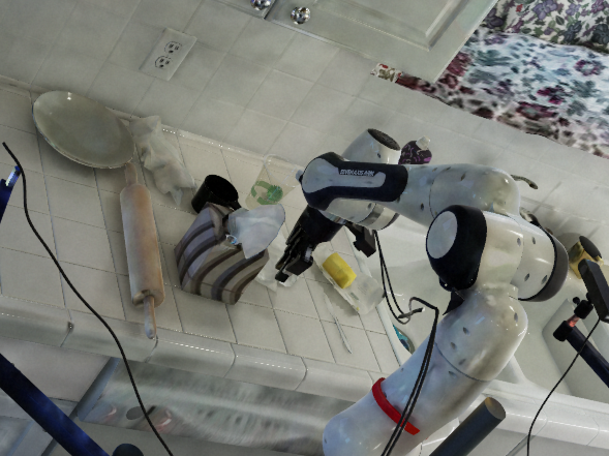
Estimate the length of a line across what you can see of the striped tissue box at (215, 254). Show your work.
True span: about 15.4 cm
Edges: (185, 233), (252, 281)
Apparent span = sqrt((252 - 185)^2 + (281 - 233)^2) = 82 px
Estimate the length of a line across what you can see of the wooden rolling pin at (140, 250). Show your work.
True span: about 5.7 cm
Edges: (126, 252), (158, 248)
Apparent span = sqrt((158 - 126)^2 + (252 - 248)^2) = 32 px
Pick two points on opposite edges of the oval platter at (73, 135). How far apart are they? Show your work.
True span: about 21.7 cm
Edges: (34, 100), (131, 159)
Apparent span = sqrt((131 - 34)^2 + (159 - 100)^2) = 114 px
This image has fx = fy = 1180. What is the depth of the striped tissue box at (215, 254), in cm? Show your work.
Depth = focal length * true span / apparent span = 1180 * 15.4 / 82 = 221.6 cm
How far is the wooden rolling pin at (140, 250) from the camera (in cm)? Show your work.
Depth = focal length * true span / apparent span = 1180 * 5.7 / 32 = 210.2 cm
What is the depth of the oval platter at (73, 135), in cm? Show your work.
Depth = focal length * true span / apparent span = 1180 * 21.7 / 114 = 224.6 cm
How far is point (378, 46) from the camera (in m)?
2.06
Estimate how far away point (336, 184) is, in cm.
194.0
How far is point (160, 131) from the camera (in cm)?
242.4
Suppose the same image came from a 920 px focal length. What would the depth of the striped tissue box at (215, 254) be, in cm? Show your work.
Depth = focal length * true span / apparent span = 920 * 15.4 / 82 = 172.8 cm
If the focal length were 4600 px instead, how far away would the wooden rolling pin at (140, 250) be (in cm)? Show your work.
Depth = focal length * true span / apparent span = 4600 * 5.7 / 32 = 819.4 cm
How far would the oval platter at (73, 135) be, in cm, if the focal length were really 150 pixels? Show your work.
Depth = focal length * true span / apparent span = 150 * 21.7 / 114 = 28.6 cm
